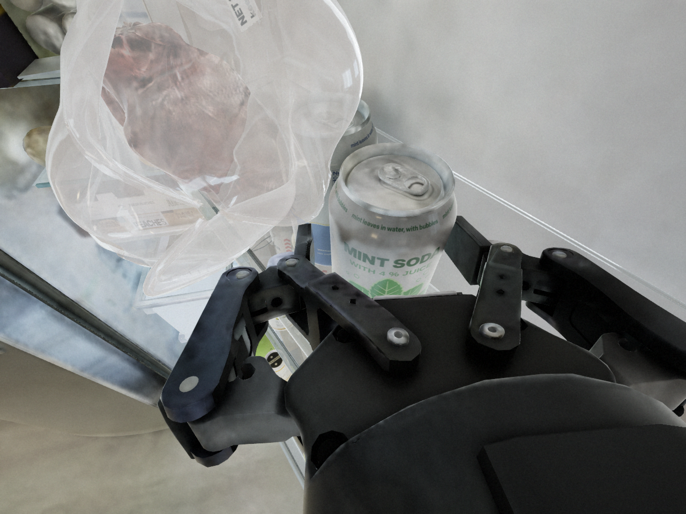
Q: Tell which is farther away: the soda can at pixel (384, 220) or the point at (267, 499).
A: the point at (267, 499)
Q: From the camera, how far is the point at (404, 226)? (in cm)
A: ~13 centimetres
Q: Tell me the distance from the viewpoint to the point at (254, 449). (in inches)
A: ~42 inches
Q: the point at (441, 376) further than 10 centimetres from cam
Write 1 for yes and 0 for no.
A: 0
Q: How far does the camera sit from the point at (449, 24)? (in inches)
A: ~6 inches
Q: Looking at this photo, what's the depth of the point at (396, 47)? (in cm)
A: ~17 centimetres
